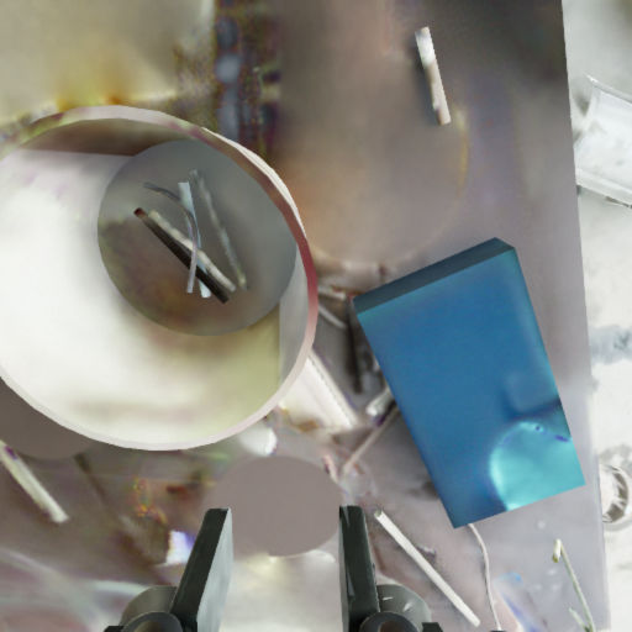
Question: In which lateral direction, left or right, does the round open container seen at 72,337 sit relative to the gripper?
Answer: Easy: left.

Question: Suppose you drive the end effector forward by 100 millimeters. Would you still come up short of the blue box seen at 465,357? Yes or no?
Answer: no

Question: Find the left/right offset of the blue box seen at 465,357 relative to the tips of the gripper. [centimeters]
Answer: For the blue box seen at 465,357: 7.8 centimeters right.

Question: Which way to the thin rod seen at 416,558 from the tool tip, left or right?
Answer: Right, judging by the image.

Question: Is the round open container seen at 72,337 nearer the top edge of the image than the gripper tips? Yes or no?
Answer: Yes.

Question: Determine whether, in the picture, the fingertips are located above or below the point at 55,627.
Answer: In the picture, the fingertips are above the point at 55,627.

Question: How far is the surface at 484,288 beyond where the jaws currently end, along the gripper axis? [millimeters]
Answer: Roughly 79 millimeters.

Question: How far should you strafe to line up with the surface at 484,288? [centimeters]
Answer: 8.2 centimeters right, roughly.

